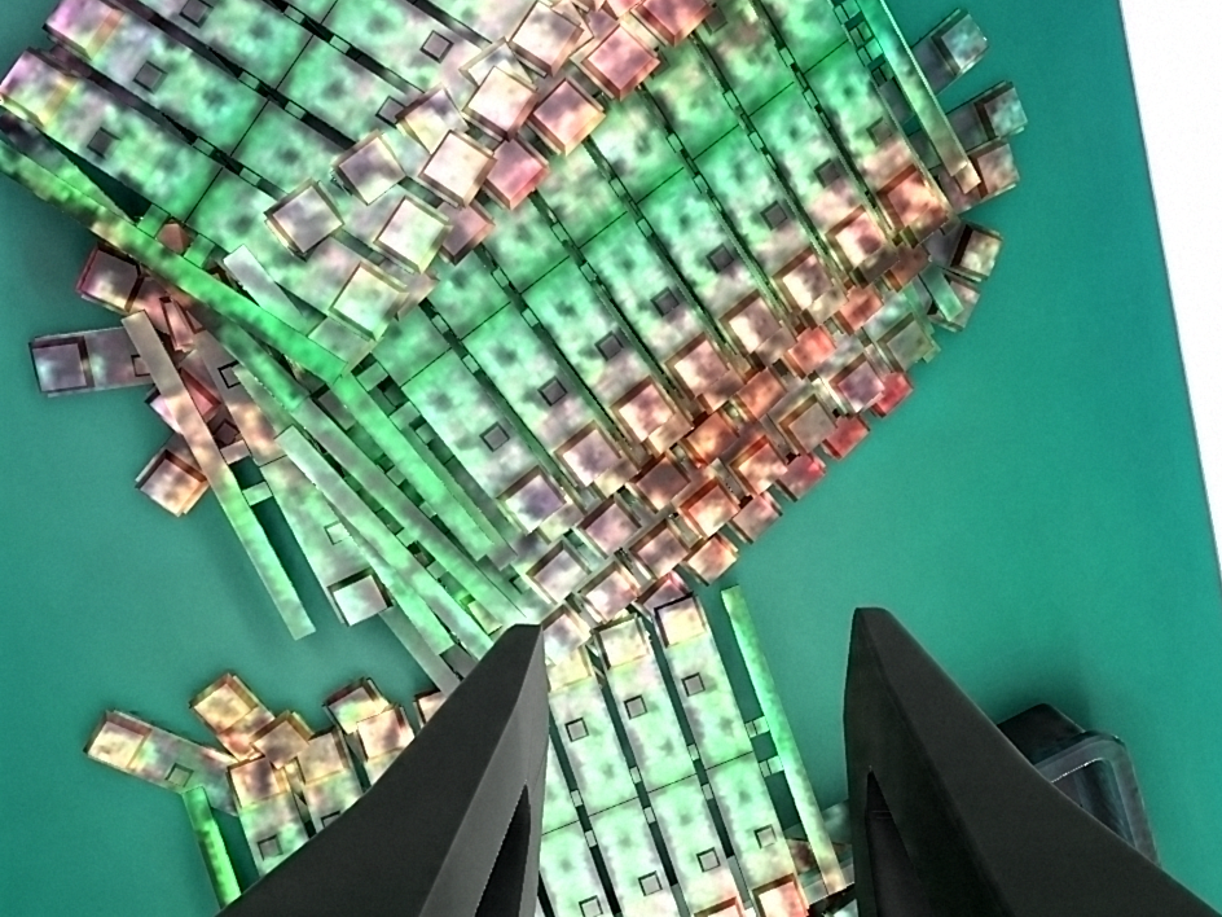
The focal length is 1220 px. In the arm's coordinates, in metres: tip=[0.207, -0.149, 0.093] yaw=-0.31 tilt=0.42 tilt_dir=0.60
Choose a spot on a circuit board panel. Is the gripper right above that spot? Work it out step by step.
Circuit board panel: pixel (605, 57)
Where the gripper would land: (552, 437)
Offset right in the image ≈ 0.008 m
Offset up in the image ≈ 0.060 m
Image right, in the arm's axes = (cos(yaw), sin(yaw)) = (cos(-0.31), sin(-0.31)) = (0.952, -0.305)
Image up, in the arm's axes = (-sin(yaw), cos(yaw)) = (0.305, 0.952)
Move = offset right × image right + offset up × image up = 0.008 × (0.952, -0.305) + 0.060 × (0.305, 0.952) = (0.026, 0.055) m
Goal = tip + move = (0.207, -0.149) + (0.026, 0.055) = (0.233, -0.094) m
Distance to move = √(0.026² + 0.055²) = 0.061 m
Lined up (within 0.02 m)? 0.061 ≥ 0.02, so no
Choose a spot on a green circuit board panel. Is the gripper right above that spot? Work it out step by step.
Green circuit board panel: pixel (124, 143)
Where the gripper would land: (552, 437)
Offset right in the image ≈ -0.062 m
Offset up in the image ≈ 0.047 m
Image right, in the arm's axes = (cos(yaw), sin(yaw)) = (cos(-0.31), sin(-0.31)) = (0.952, -0.305)
Image up, in the arm's axes = (-sin(yaw), cos(yaw)) = (0.305, 0.952)
Move = offset right × image right + offset up × image up = -0.062 × (0.952, -0.305) + 0.047 × (0.305, 0.952) = (-0.045, 0.064) m
Goal = tip + move = (0.207, -0.149) + (-0.045, 0.064) = (0.162, -0.085) m
Distance to move = √((-0.045)² + 0.064²) = 0.078 m
Lined up (within 0.02 m)? 0.078 ≥ 0.02, so no
